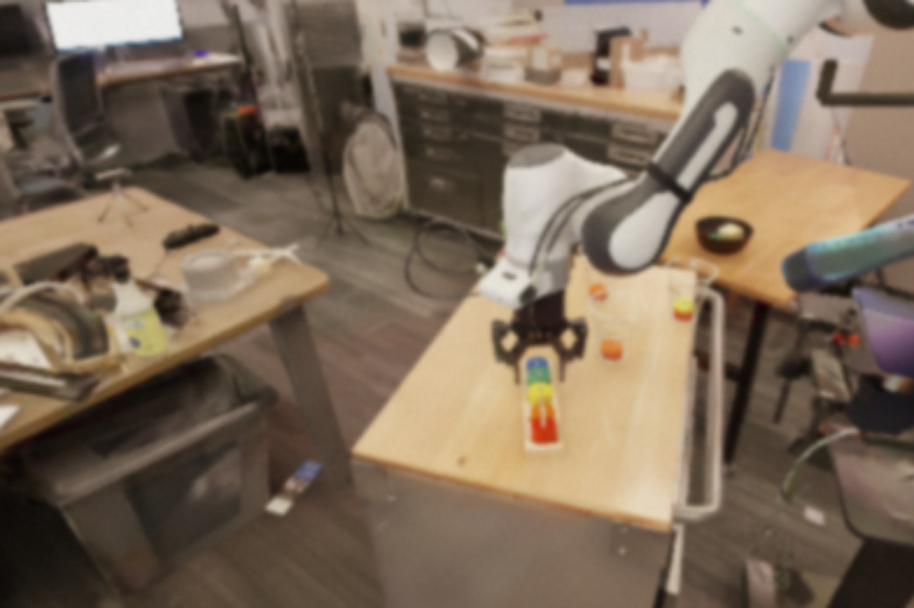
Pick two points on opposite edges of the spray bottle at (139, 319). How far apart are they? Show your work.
True span ≈ 23.9 cm
Edge pixels: (111, 256), (157, 358)
Apparent span = sqrt((157 - 111)^2 + (358 - 256)^2) = 112 px
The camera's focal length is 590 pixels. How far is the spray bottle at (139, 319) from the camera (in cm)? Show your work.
Distance = focal length * true span / apparent span = 590 * 23.9 / 112 = 125.9 cm
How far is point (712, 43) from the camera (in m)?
0.639
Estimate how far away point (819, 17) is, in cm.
65.3
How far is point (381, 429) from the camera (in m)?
0.875
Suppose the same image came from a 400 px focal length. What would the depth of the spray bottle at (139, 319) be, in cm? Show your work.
Distance = focal length * true span / apparent span = 400 * 23.9 / 112 = 85.4 cm
